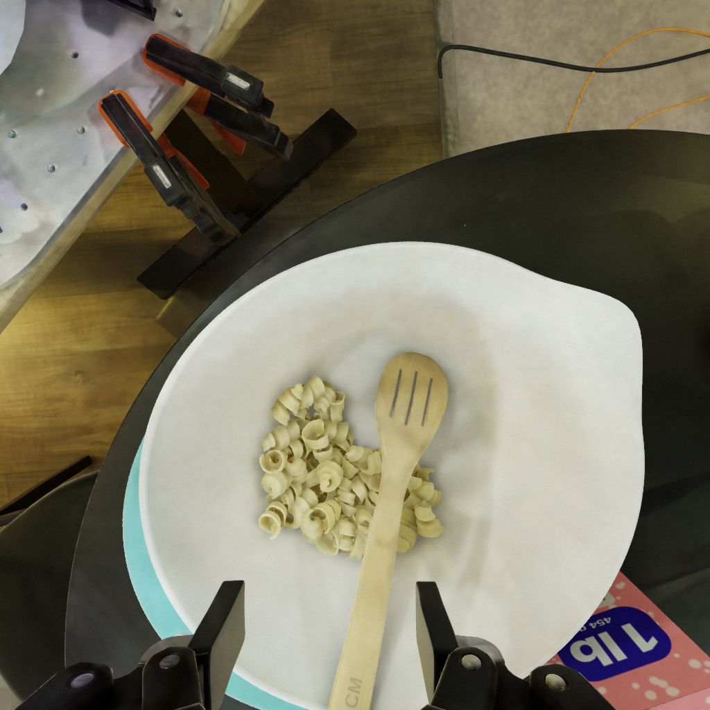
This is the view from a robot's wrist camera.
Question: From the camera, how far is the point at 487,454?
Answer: Roughly 14.8 inches from the viewpoint.

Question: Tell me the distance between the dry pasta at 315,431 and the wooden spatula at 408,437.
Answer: 3.3 inches or so.

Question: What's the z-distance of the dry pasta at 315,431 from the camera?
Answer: The camera is 15.0 inches from the dry pasta at 315,431.

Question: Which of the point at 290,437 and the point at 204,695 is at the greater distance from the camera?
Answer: The point at 290,437 is the farther one.

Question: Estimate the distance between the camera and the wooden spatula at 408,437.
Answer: Close to 13.9 inches.

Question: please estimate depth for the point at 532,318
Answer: About 10.8 inches.

